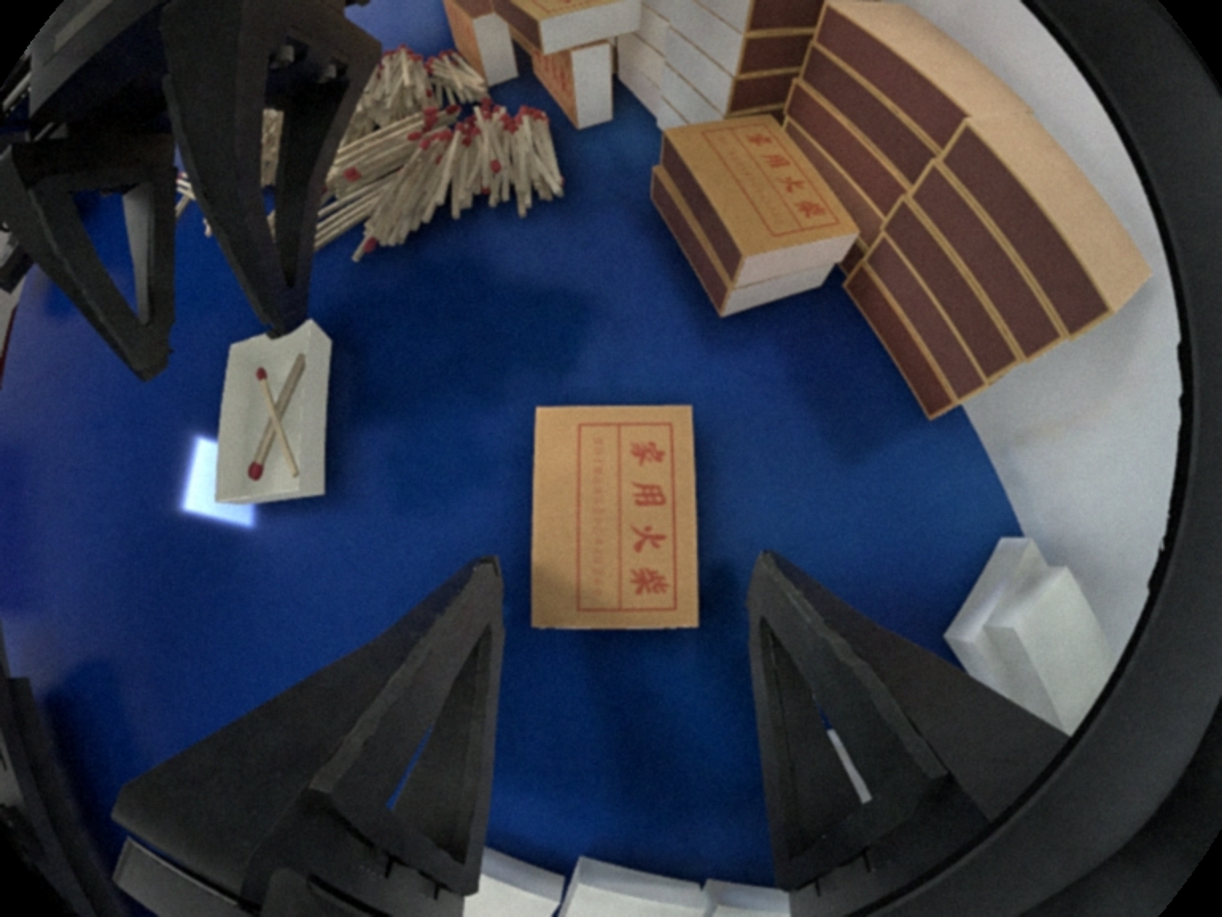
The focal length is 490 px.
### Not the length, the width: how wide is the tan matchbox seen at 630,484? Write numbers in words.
thirty-five millimetres

